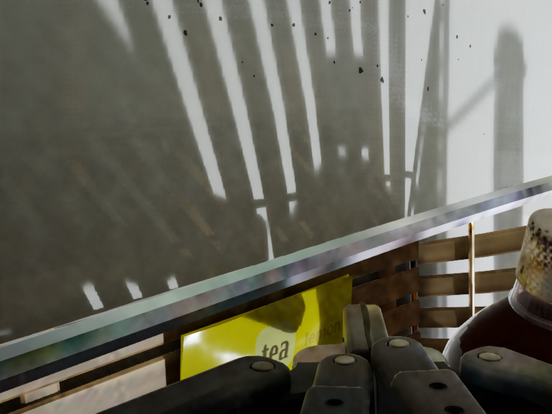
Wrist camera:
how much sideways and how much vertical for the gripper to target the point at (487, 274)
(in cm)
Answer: right: 5.0 cm / up: 0.3 cm
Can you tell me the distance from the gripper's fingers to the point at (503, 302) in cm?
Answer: about 4.8 cm
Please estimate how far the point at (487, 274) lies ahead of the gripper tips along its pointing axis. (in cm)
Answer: about 5.0 cm
